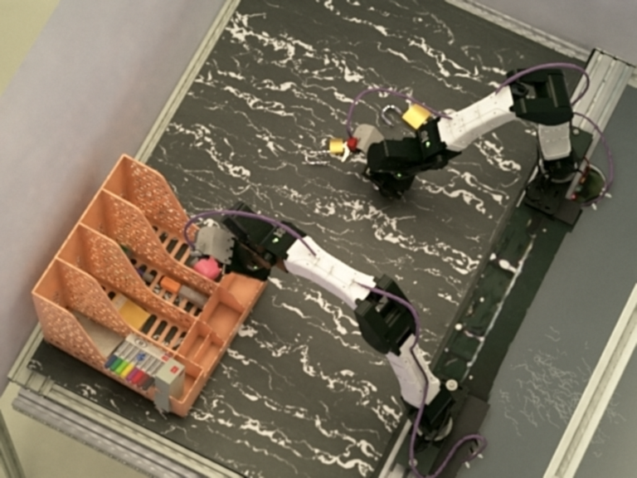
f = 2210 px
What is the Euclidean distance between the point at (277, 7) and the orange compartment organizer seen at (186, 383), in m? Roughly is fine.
approx. 0.8 m
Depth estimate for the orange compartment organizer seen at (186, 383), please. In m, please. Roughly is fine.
approx. 4.3 m
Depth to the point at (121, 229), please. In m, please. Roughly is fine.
approx. 4.3 m
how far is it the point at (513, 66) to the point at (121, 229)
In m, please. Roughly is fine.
approx. 0.9 m
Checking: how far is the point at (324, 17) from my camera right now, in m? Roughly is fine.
approx. 4.6 m
